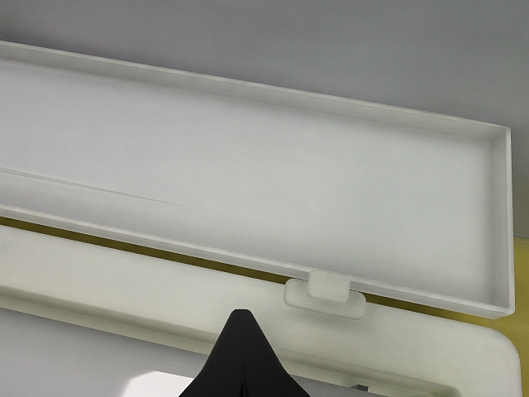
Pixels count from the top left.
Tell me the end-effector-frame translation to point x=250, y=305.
0.003 metres to the right / 0.014 metres down / 0.026 metres forward.
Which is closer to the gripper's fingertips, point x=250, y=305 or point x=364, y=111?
Point x=250, y=305.
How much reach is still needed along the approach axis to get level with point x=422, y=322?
0.020 metres.
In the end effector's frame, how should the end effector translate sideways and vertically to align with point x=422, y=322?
0.059 metres to the right / 0.017 metres down.
